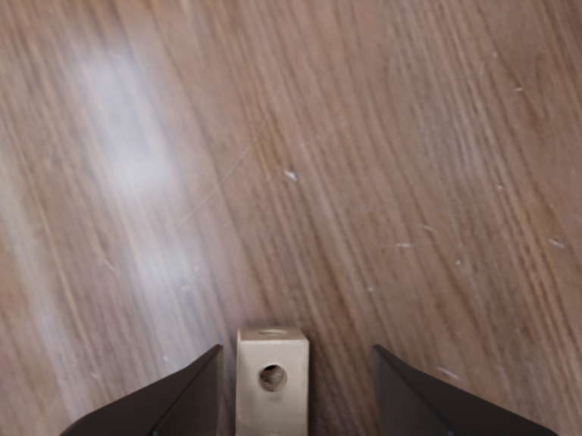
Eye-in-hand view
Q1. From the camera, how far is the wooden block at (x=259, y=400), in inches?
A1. The wooden block at (x=259, y=400) appears at a camera distance of 7.5 inches.

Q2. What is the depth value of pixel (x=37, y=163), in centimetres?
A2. Pixel (x=37, y=163) sits 20.9 centimetres from the camera.

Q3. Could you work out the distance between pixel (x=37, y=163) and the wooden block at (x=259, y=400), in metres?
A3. The wooden block at (x=259, y=400) lies at a distance from pixel (x=37, y=163) of about 0.145 metres.

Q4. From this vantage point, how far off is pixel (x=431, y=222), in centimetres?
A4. The depth of pixel (x=431, y=222) is 23.2 centimetres.

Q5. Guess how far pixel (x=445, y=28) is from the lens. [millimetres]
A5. Relative to the camera, pixel (x=445, y=28) sits at a depth of 236 millimetres.

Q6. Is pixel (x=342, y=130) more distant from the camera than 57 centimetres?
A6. No.

